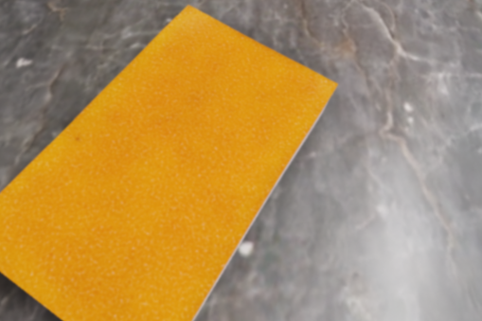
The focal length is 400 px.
the orange cleaning sponge @ (109, 256) width estimate (centimetres): 7
the orange cleaning sponge @ (109, 256) length (centimetres): 11
